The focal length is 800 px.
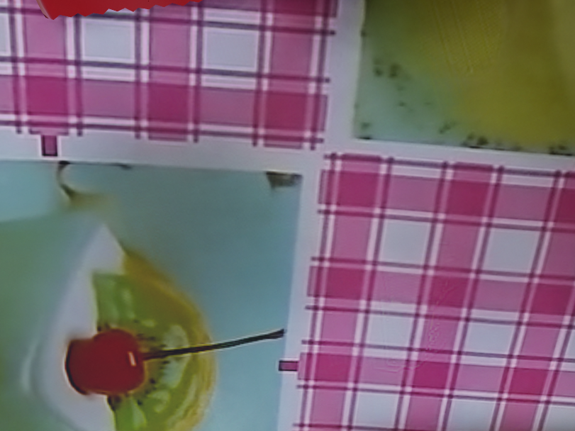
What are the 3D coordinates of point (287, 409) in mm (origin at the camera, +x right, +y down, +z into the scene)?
(0, 54, 225)

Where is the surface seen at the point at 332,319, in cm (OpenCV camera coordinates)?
(1.2, 2.7, 21.2)

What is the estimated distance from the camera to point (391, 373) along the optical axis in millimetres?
220

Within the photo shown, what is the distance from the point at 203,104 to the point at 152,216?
0.032 metres

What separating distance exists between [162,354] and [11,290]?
0.138 ft

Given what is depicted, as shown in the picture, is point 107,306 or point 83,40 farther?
point 107,306

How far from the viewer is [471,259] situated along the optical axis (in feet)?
0.668

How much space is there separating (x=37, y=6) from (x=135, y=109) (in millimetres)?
30

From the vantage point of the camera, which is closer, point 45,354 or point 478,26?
point 478,26

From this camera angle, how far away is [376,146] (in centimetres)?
19.1

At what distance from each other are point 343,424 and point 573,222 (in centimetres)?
8.5

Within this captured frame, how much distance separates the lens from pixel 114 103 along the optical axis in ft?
0.603

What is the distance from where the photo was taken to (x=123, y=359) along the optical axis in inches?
8.42

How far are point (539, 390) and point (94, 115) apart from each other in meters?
0.140

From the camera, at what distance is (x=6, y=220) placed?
7.61 inches

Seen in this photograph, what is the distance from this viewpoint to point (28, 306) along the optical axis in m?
0.204

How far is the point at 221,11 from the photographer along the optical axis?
176 millimetres

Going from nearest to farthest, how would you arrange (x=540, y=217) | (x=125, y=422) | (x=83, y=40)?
(x=83, y=40)
(x=540, y=217)
(x=125, y=422)

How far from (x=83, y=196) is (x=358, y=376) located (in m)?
0.089

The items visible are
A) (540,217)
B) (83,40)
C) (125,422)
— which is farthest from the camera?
(125,422)

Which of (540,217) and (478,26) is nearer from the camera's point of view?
(478,26)

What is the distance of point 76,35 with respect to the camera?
0.176 metres

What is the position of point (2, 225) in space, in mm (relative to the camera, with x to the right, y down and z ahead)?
(-69, 2, 194)
